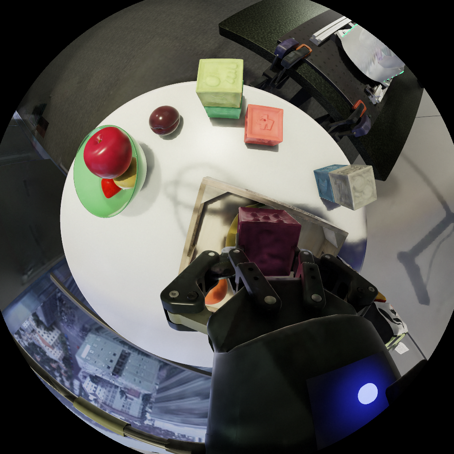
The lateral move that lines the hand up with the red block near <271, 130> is 2.3 cm to the right.
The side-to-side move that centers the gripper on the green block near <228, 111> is 4.0 cm to the left.
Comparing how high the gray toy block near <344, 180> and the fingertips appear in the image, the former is higher.
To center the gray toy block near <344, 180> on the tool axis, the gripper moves 12.6 cm to the right and 7.2 cm up.
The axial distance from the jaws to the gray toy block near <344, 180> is 4.9 cm.
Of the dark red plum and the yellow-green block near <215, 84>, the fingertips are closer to the yellow-green block.
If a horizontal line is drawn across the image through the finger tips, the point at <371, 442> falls below it.
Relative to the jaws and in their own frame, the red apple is 18.3 cm to the left, 11.6 cm up and 1.9 cm forward.
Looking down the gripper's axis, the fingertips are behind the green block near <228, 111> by 11.1 cm.
